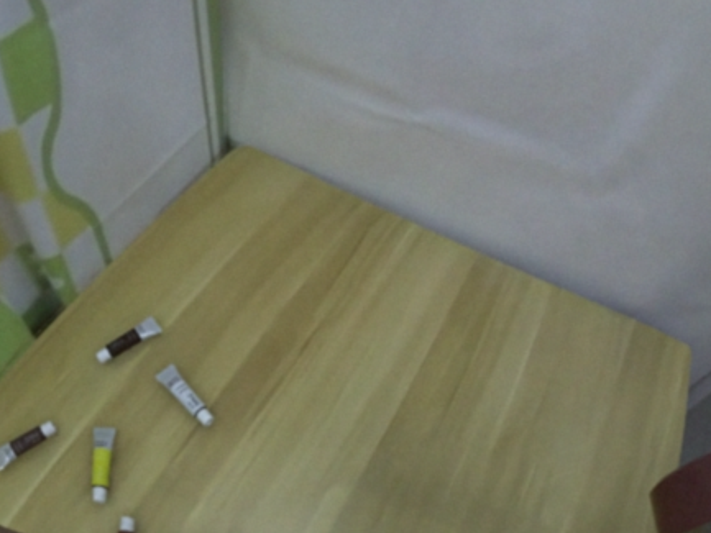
From where the camera stands, is the black watercolor tube at (120, 341) or the yellow-green watercolor tube at (99, 455) closer?
The yellow-green watercolor tube.

Determine whether the white paint tube at (171, 376) is located at a distance greater than 800 mm from the camera. Return a boolean.
False

I want to know how far the dark brown paint tube at (4, 451) is from the camera.
365 mm.

